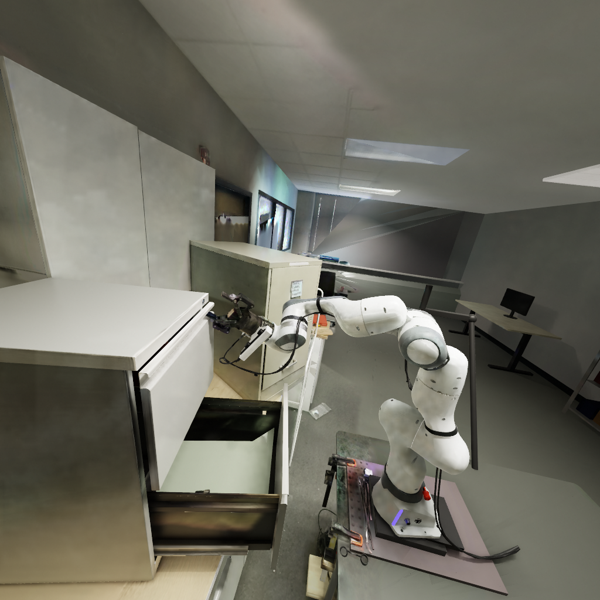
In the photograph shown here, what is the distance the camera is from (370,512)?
0.786 metres

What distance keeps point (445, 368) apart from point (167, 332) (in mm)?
677

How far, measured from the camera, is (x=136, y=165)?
2.953ft

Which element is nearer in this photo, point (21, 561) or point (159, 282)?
point (21, 561)

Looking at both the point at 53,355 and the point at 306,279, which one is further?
the point at 306,279

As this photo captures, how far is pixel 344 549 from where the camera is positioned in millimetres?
701

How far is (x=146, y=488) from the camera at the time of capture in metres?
0.718

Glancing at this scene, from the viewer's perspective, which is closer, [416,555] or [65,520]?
[65,520]

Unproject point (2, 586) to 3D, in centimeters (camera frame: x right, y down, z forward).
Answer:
(-72.7, 70.2, 54.3)

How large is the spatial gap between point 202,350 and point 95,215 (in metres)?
0.627

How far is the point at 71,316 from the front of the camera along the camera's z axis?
474 millimetres

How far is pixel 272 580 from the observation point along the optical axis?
1191 millimetres

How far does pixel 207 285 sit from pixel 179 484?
0.886m

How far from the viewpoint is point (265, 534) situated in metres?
0.603

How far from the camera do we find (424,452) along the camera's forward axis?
0.639m

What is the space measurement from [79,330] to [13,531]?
501 millimetres

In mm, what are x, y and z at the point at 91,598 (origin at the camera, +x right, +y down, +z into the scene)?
(-510, 731, 544)
